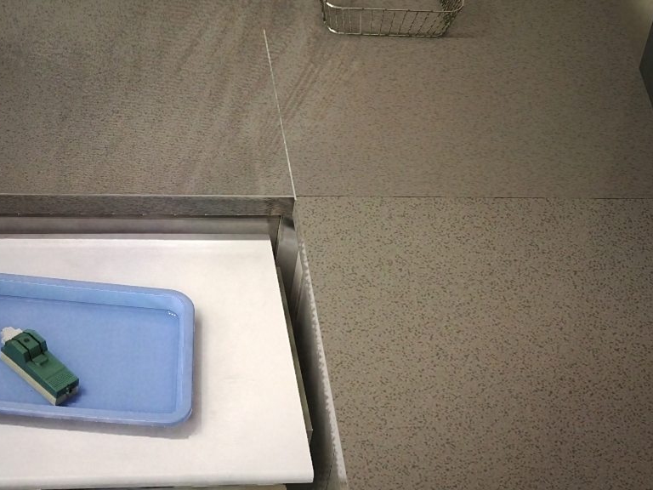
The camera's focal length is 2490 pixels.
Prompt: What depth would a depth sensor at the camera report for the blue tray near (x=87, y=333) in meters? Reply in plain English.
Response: About 3.57 metres from the camera.

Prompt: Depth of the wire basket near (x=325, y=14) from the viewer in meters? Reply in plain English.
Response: Depth: 3.97 metres.

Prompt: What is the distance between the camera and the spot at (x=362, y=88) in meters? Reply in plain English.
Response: Close to 3.90 metres.

